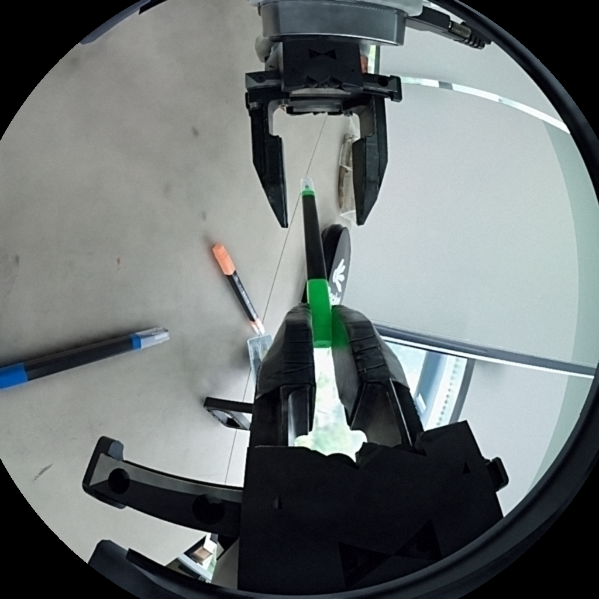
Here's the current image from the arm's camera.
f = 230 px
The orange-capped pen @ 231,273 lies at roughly 9 in from the camera.
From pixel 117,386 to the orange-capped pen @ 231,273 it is 6 in.
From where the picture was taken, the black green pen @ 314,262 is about 5 in away.
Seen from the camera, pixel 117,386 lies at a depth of 5 in.
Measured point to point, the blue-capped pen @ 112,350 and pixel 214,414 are 7 in apart.
